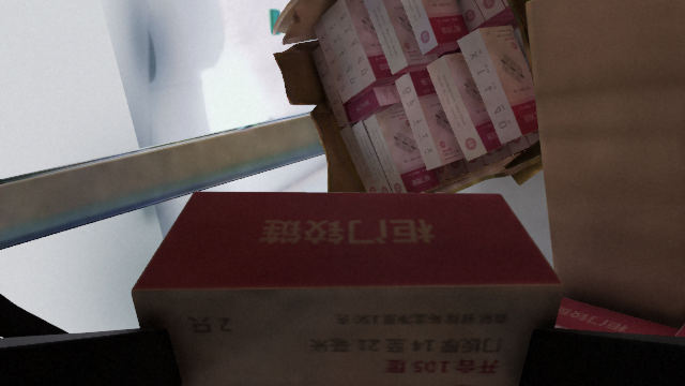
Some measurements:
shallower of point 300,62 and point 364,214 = point 364,214
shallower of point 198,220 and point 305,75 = point 198,220
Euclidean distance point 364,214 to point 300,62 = 642 mm
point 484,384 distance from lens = 77 mm
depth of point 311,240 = 79 mm
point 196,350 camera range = 76 mm
